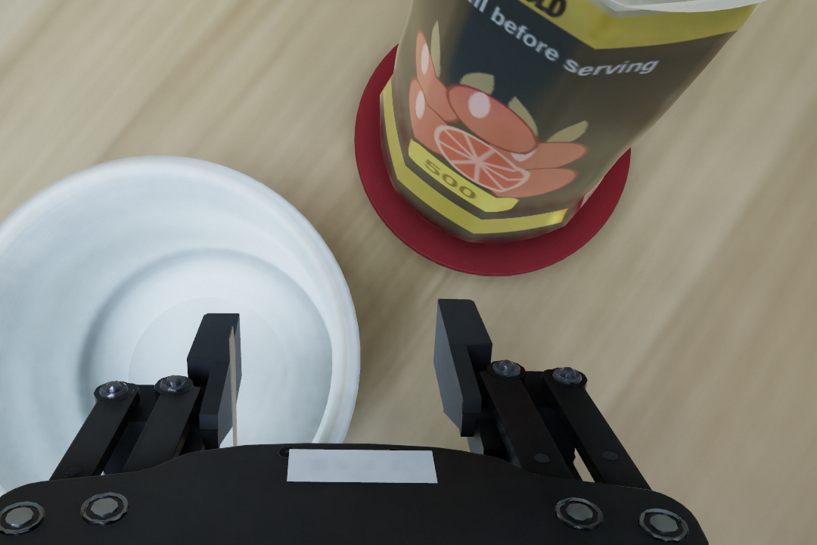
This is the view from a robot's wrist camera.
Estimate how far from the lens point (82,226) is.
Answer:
~206 millimetres
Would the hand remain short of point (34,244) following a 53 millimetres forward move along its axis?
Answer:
No
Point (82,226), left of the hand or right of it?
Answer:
Left
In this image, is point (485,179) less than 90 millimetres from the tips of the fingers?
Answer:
Yes
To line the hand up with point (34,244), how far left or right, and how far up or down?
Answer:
69 millimetres left and 11 millimetres up
